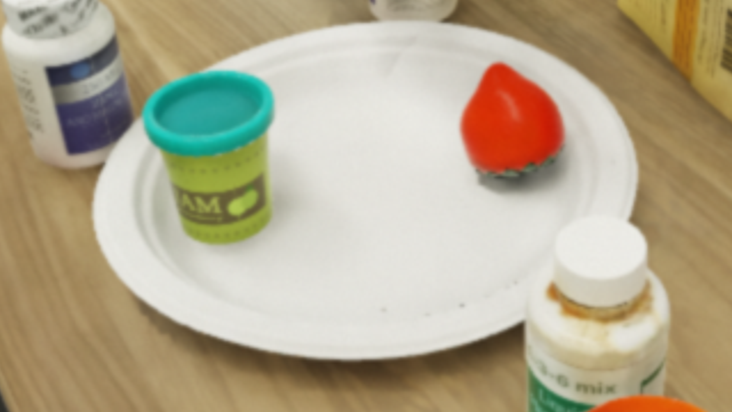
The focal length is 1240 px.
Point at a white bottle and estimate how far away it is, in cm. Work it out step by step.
Location: (85, 111)
Opposite edges: (20, 103), (125, 77)
Apparent span = √((125 - 20)² + (103 - 77)²) = 108 px
True span ≈ 4.5 cm
Depth = focal length × true span / apparent span = 1240 × 4.5 / 108 = 51.7 cm
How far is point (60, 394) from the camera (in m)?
0.439
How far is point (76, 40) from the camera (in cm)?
51.5
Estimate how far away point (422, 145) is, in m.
0.549
